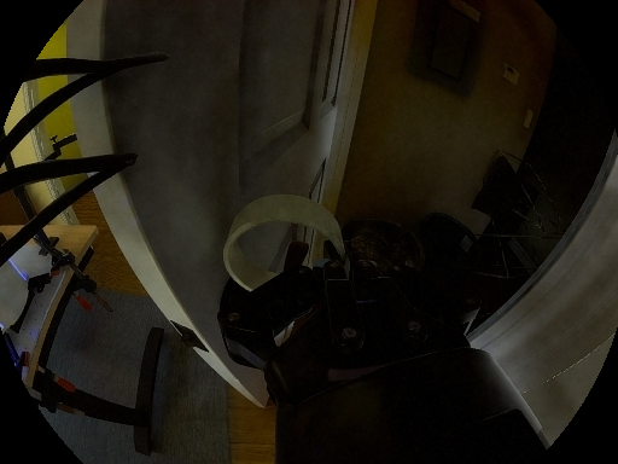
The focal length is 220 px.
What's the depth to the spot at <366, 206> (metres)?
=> 1.164 metres
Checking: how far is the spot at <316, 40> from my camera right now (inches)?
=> 10.4 inches
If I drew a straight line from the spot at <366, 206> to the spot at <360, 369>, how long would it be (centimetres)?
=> 115.5 centimetres
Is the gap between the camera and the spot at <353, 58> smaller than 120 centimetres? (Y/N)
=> Y
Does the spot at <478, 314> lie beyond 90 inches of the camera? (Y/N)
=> N
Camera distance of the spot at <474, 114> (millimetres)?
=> 823 millimetres
